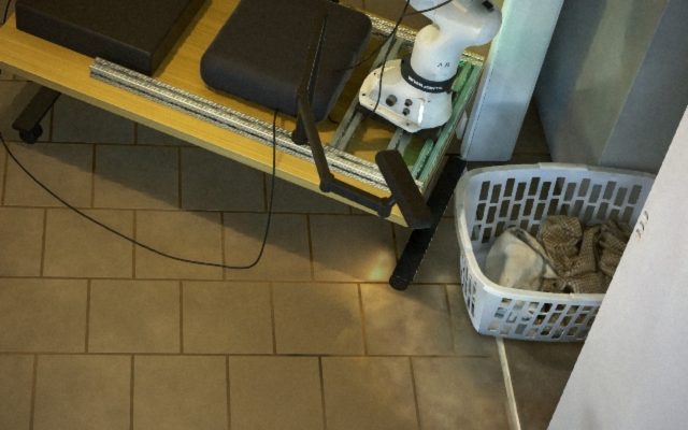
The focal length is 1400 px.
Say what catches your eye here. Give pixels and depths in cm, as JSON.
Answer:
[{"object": "white laundry basket", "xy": [464, 195], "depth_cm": 345.5}]

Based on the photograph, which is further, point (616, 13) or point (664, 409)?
point (616, 13)

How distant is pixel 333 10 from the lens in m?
3.428

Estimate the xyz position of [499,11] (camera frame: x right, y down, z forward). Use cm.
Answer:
(33.7, -44.2, 304.6)

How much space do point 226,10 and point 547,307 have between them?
1.099 metres

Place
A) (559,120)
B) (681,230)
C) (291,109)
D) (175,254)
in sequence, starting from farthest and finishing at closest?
1. (559,120)
2. (175,254)
3. (291,109)
4. (681,230)

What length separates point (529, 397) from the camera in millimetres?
3372

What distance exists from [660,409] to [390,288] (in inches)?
40.97

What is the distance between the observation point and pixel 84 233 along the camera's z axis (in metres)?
3.502

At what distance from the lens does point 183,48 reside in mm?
3430

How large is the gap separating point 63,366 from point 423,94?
1.043 m

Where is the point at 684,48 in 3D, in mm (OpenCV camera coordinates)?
(789, -385, 3253)

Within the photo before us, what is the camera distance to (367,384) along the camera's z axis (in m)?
3.336

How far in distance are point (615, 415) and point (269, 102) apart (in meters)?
1.082

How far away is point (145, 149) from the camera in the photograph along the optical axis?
3705 millimetres

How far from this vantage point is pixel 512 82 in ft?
11.888

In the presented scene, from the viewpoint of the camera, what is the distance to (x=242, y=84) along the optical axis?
3280 millimetres

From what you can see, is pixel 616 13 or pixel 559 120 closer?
pixel 616 13
